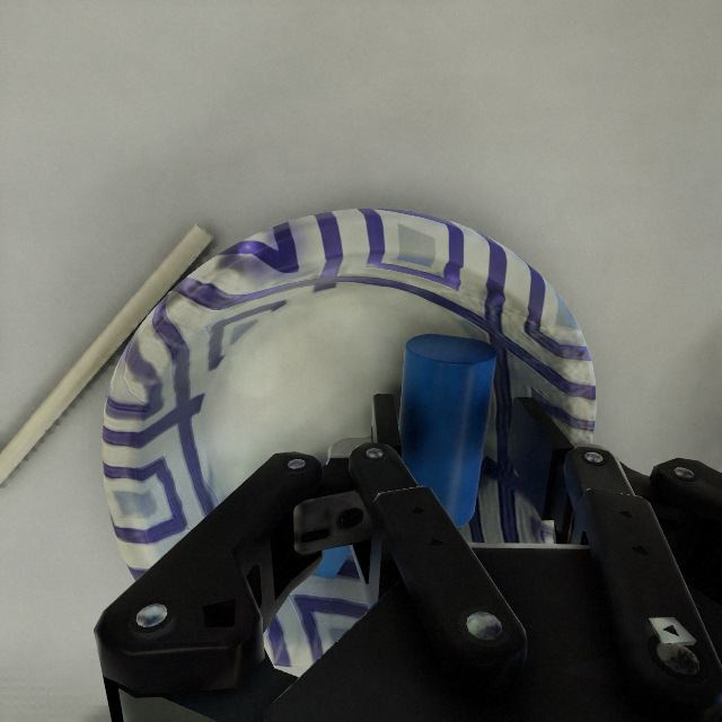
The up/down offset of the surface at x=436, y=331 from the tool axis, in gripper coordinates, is 3 centimetres up.
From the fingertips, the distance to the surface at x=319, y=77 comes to 11 centimetres.
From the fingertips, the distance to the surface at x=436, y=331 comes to 3 centimetres.
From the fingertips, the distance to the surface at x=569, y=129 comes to 10 centimetres.
